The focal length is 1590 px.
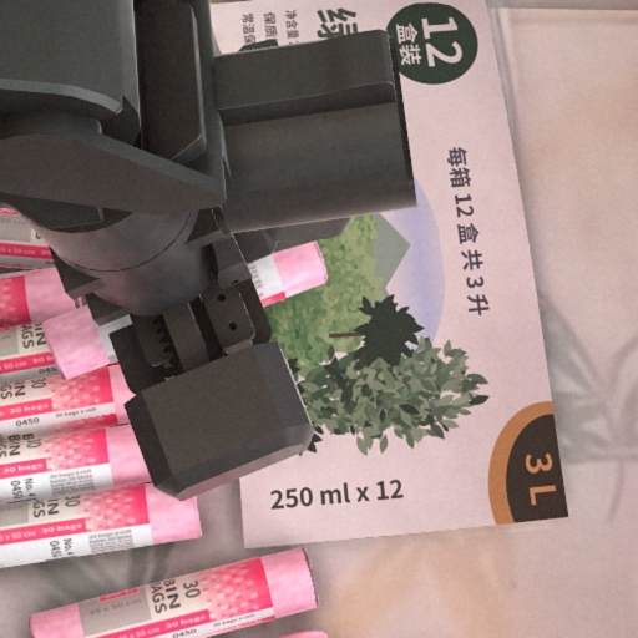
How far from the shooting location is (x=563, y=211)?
0.781 m

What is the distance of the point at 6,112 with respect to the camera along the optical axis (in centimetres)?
42.2

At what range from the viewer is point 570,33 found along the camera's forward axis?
82.2cm

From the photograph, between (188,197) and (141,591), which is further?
(141,591)

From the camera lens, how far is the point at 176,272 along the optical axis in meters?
0.558

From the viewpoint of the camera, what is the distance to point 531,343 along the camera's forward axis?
745 mm

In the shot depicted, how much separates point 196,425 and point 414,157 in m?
0.249

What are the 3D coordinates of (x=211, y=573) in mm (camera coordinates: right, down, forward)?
(-46, 109, 680)

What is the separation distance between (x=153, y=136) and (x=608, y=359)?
34.9cm

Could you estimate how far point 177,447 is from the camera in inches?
22.61

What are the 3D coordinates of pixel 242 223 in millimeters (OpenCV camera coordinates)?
(-24, -30, 499)

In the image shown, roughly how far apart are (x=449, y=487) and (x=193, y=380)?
184mm

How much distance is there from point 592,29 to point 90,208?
0.416 metres

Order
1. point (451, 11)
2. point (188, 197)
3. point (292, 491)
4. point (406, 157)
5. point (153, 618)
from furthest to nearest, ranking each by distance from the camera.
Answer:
point (451, 11) > point (292, 491) > point (153, 618) > point (406, 157) > point (188, 197)

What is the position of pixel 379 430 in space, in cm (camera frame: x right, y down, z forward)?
(2.8, 5.1, 72.7)

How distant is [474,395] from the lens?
735 millimetres

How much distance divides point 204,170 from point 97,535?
0.879 ft

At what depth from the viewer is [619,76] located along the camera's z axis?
81.2 cm

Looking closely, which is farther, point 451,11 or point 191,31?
point 451,11

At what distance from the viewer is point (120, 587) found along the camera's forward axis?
70.1 cm

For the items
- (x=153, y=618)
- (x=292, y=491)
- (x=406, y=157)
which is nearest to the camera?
(x=406, y=157)

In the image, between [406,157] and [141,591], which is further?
[141,591]

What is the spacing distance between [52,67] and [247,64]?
3.08 inches
